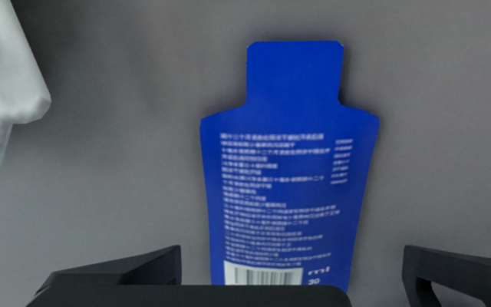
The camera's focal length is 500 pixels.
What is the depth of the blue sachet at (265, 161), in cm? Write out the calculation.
Physical span ≈ 6.5 cm
Opposite edges: (202, 158), (368, 168)
Apparent span = √((368 - 202)² + (168 - 158)²) = 166 px
Depth = focal length × physical span / apparent span = 500 × 6.5 / 166 = 19.6 cm
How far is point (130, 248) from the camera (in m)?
0.228
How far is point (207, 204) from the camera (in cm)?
20.7
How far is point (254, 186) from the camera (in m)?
0.194
